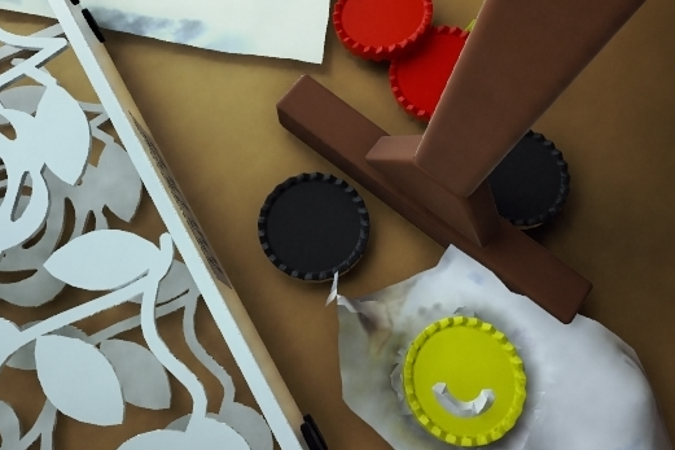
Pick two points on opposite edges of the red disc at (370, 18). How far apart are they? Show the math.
True size ≈ 3.1 cm
Opposite edges: (335, 27), (432, 5)
Apparent size = √((432 - 335)² + (27 - 5)²) = 99 px
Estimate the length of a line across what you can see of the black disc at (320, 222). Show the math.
True size ≈ 3.1 cm
Opposite edges: (264, 251), (364, 201)
Apparent size = √((364 - 264)² + (251 - 201)²) = 112 px
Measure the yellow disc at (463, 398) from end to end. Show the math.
True size ≈ 3.1 cm
Opposite edges: (463, 316), (463, 445)
Apparent size = 445 - 316 = 129 px
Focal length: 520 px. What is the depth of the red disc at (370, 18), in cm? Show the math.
Distance from the camera = focal length · true size / apparent size = 520 · 3.1 / 99 = 16.3 cm
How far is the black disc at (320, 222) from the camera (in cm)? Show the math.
Distance from the camera = focal length · true size / apparent size = 520 · 3.1 / 112 = 14.4 cm
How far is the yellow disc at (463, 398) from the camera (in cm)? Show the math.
Distance from the camera = focal length · true size / apparent size = 520 · 3.1 / 129 = 12.5 cm
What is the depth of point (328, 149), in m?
0.150
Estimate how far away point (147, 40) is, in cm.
16.7
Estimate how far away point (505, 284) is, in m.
0.145
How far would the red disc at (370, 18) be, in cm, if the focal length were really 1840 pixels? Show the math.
Distance from the camera = focal length · true size / apparent size = 1840 · 3.1 / 99 = 57.6 cm
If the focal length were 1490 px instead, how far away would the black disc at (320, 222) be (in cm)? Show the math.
Distance from the camera = focal length · true size / apparent size = 1490 · 3.1 / 112 = 41.2 cm
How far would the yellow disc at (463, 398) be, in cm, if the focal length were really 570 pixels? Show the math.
Distance from the camera = focal length · true size / apparent size = 570 · 3.1 / 129 = 13.7 cm
